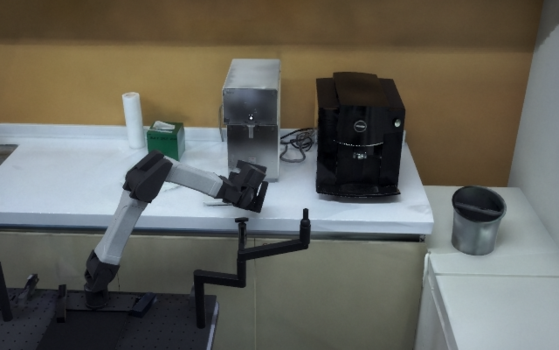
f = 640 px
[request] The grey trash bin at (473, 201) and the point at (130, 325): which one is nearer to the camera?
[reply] The point at (130, 325)
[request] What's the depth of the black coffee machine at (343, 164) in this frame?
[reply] 2.19 m
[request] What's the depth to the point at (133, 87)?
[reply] 2.55 m
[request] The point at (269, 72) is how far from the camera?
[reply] 2.19 m
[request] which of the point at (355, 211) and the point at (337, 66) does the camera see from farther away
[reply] The point at (337, 66)
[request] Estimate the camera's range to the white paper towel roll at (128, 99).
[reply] 2.44 m
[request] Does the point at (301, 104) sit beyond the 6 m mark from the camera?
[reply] No
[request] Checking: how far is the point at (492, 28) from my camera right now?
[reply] 2.41 m
